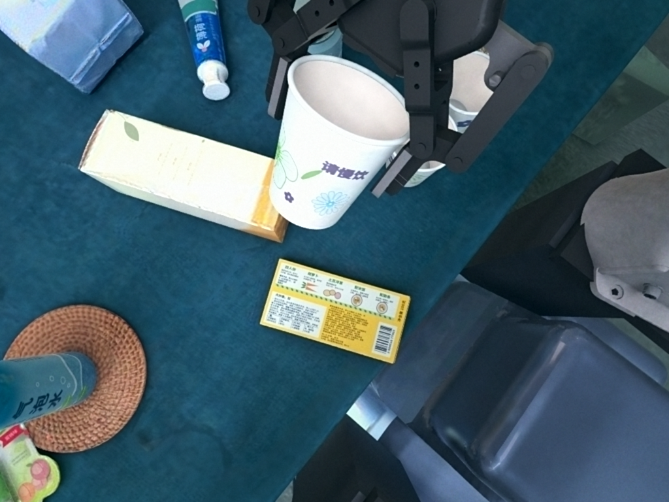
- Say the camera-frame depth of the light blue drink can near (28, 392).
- 32.1 cm
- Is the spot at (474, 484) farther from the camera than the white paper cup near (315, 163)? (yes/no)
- yes
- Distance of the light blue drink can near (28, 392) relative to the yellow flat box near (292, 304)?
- 24.1 cm
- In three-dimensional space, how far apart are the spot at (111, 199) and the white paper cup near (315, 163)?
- 36.5 cm
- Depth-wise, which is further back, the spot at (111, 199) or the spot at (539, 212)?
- the spot at (539, 212)
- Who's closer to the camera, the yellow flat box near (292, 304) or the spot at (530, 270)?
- the yellow flat box near (292, 304)
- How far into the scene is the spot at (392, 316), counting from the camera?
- 42.5 cm
